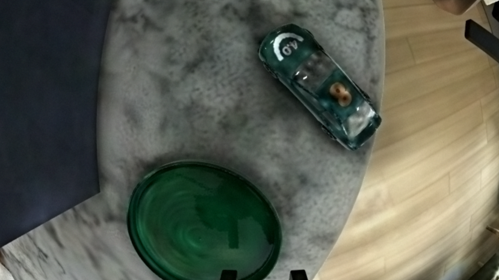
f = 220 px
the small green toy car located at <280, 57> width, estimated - 0.024 metres
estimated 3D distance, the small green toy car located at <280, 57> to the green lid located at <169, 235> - 0.113 metres
